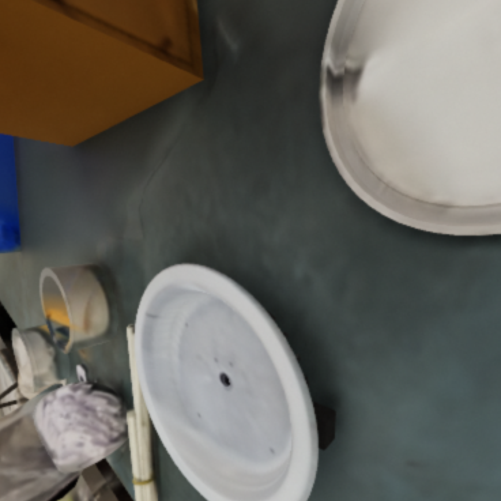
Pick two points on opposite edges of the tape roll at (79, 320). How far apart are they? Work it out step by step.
True span ≈ 8.5 cm
Edges: (69, 265), (89, 346)
Span in the image = √((89 − 69)² + (346 − 265)²) = 83 px
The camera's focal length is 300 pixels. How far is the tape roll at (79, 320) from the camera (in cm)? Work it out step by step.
Depth = focal length × true span / span in the image = 300 × 8.5 / 83 = 30.7 cm
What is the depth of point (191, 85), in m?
0.185
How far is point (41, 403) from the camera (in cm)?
32.7
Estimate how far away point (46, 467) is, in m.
0.318
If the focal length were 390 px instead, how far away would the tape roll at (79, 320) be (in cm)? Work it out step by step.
Depth = focal length × true span / span in the image = 390 × 8.5 / 83 = 39.9 cm
